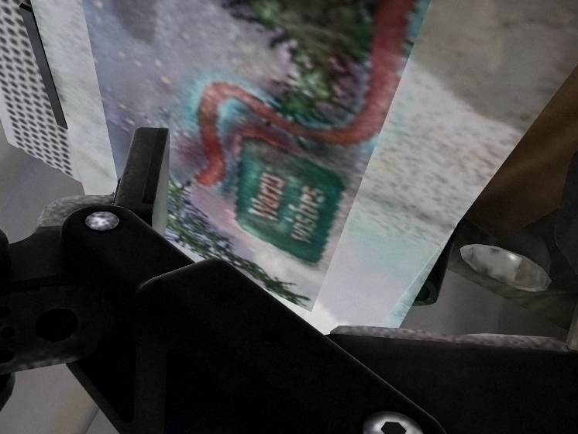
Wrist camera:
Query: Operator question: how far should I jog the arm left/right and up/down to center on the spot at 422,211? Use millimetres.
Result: 19 to the right and 22 down
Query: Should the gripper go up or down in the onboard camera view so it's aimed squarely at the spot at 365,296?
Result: down
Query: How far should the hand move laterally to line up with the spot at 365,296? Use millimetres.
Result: 15 to the right
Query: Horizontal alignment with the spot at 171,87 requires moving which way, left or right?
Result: left
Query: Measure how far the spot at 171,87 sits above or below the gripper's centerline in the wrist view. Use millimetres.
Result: 3 up
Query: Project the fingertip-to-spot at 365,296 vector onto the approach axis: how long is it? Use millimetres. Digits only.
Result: 63
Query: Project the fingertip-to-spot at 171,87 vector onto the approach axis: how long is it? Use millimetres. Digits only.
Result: 37
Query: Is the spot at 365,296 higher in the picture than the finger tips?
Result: no
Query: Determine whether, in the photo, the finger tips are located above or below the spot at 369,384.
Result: above
